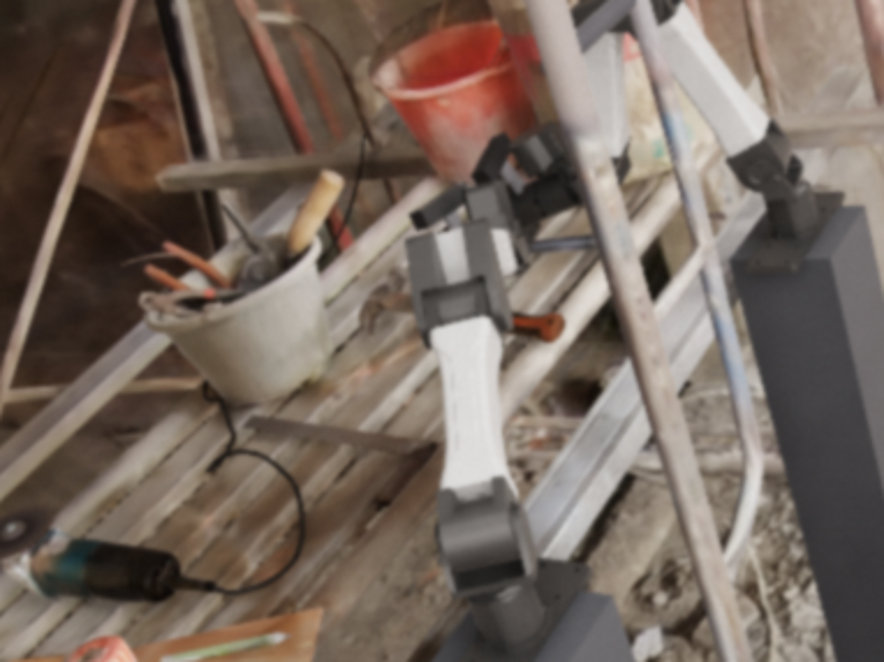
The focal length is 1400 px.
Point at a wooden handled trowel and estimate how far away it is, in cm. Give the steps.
Location: (327, 184)
Edges: (284, 259), (336, 174)
Span in the image = √((336 − 284)² + (259 − 174)²) = 100 px
Physical span ≈ 13.9 cm
Distance = focal length × physical span ÷ span in the image = 1400 × 13.9 ÷ 100 = 194.6 cm
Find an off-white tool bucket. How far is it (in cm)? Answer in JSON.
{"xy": [292, 318], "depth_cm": 186.3}
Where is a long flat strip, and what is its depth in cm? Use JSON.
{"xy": [408, 447], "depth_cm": 169.3}
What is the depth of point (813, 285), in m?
1.805
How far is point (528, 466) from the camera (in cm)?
311.2
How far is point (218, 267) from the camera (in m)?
2.013
